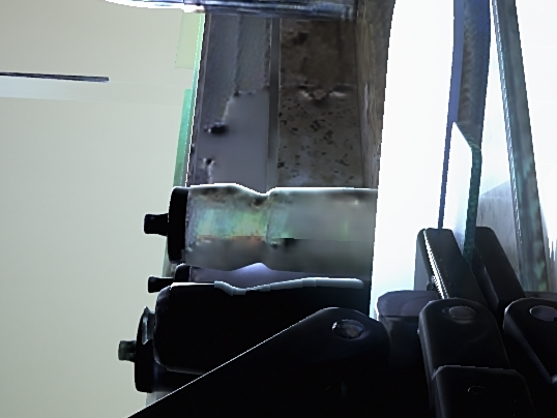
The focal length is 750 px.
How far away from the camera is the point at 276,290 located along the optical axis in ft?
1.93

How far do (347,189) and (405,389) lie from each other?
23.07 inches

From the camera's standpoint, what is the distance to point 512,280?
0.14 m

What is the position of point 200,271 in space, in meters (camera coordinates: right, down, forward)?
(-0.077, 0.061, 0.737)

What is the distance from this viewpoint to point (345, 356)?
4.32 inches

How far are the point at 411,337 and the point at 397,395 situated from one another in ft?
0.04

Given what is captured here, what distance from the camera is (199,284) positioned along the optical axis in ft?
1.96

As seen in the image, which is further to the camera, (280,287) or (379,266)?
(280,287)

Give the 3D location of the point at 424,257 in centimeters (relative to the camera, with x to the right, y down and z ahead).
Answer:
(3.0, 1.0, 15.4)

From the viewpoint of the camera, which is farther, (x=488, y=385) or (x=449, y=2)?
(x=449, y=2)

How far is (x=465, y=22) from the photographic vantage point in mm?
168

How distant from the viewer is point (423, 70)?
215mm

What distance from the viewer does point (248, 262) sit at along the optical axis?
69.2 centimetres

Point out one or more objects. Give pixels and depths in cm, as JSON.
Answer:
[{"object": "white bottle", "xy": [305, 233], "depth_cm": 67.0}]

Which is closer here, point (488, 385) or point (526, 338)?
point (488, 385)

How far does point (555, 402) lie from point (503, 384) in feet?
0.04

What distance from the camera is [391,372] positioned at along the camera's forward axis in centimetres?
11.4

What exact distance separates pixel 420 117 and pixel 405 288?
0.05m
